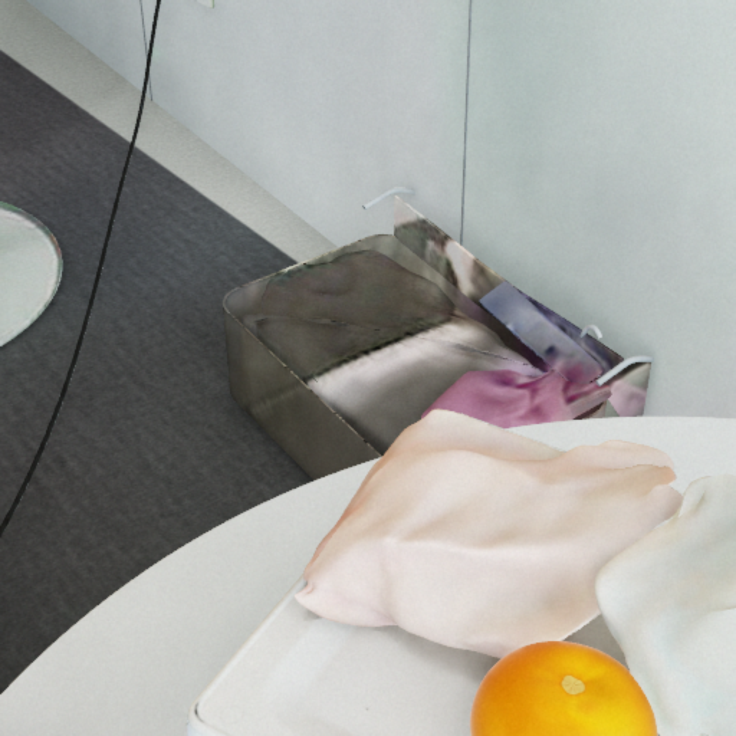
What is the depth value of the pink cloth at pixel <449, 575>? Use metres.

0.66

Is it point <341, 258> or point <209, 555> that's farther from the camera?

point <341, 258>

please estimate depth for point <135, 315>
Use metres.

2.44

What is the depth value of point <384, 285>? Use metres.

2.16

What's the distance to point <592, 716> from the camera position? Use metres.

0.57

Estimate the real-world distance between the pink cloth at pixel <449, 575> and point <592, 716>. Use metres.

0.11

Figure out whether point <614, 170> or point <424, 621> is nearer the camera.

point <424, 621>

Please compute the straight-line distance between point <135, 315> and point <614, 170>. Use metres.

0.95

